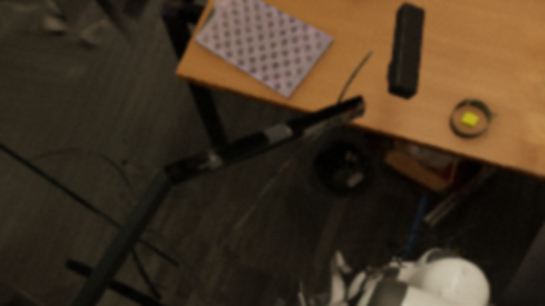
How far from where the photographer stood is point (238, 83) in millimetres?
1794

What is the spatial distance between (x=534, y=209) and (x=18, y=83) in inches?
77.62

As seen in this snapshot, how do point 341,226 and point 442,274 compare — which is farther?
point 341,226

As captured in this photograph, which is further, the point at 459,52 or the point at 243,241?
the point at 243,241

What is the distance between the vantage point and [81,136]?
9.109 ft

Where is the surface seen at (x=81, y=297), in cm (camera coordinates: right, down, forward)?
(-32.5, 24.4, 121.3)

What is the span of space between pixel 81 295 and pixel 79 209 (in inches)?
58.41

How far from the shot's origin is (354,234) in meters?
2.526

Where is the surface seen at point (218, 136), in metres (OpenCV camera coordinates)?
(-0.190, -0.056, 2.593)

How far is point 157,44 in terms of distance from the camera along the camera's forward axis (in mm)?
2922

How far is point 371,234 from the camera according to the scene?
2.521 m

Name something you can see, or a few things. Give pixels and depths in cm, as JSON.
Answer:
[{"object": "flat patterned slab", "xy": [278, 35], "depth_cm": 182.7}]

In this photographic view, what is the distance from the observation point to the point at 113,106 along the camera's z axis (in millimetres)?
2821

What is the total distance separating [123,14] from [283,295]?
133.6cm

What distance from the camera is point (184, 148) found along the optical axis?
2.719 meters

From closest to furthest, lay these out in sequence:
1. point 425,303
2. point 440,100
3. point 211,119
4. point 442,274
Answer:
point 425,303 < point 442,274 < point 440,100 < point 211,119

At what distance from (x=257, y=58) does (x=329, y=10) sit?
218 mm

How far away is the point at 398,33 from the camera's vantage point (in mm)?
1295
